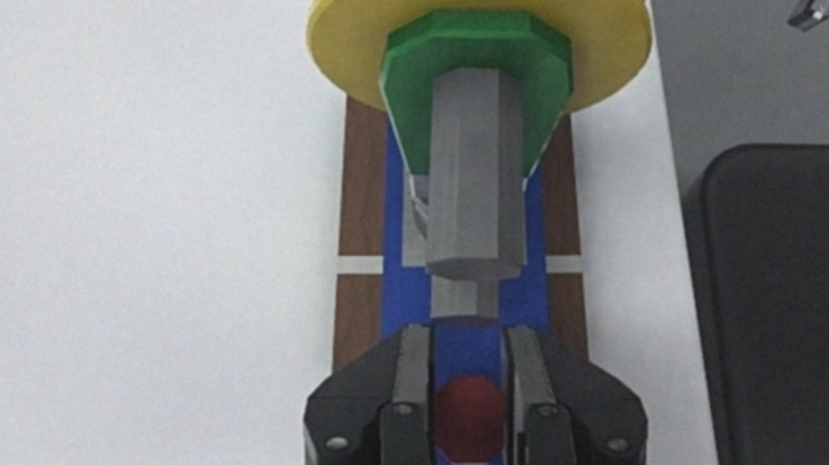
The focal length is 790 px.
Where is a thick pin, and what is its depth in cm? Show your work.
Location: (464, 128)
Edges: (474, 68), (474, 280)
Apparent span = 280 - 68 = 212 px
Actual span: about 3.2 cm
Distance from the camera = focal length * actual span / apparent span = 790 * 3.2 / 212 = 11.9 cm
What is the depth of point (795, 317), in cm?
81.5
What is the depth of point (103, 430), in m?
0.263
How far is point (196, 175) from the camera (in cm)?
30.0
